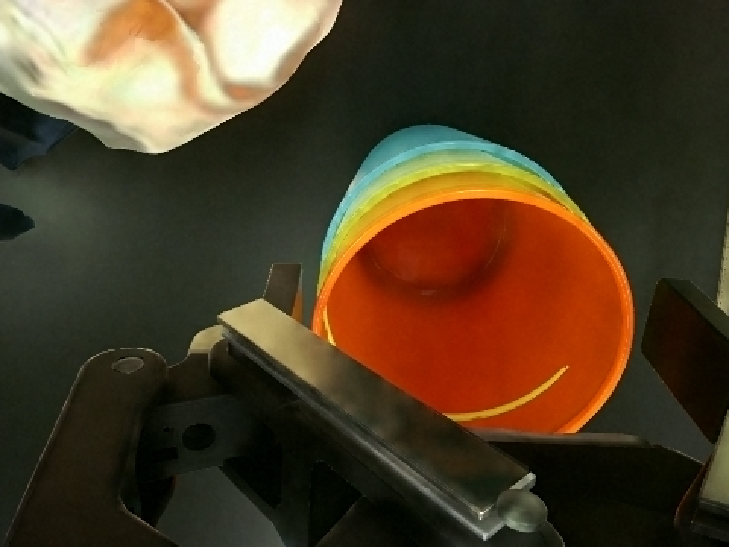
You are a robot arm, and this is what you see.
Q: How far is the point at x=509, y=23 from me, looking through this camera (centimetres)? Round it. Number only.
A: 25
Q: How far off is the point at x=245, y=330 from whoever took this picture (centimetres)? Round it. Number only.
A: 11
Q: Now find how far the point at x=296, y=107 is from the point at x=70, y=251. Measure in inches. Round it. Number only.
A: 5
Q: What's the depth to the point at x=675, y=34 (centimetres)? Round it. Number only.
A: 25
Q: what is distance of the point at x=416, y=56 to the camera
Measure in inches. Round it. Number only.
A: 10
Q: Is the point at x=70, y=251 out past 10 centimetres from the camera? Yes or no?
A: yes
